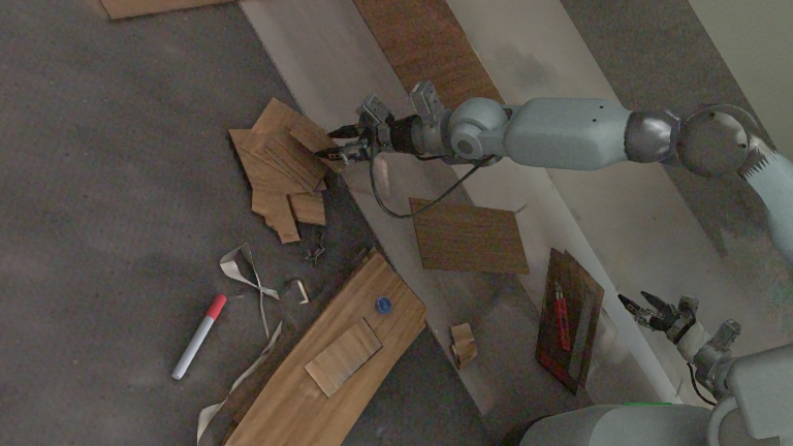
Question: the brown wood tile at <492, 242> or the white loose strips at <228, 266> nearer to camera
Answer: The white loose strips

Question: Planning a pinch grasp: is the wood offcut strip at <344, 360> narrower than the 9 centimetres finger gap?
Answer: Yes

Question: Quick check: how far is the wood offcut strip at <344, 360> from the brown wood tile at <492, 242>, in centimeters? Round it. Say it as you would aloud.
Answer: Fifty-four centimetres

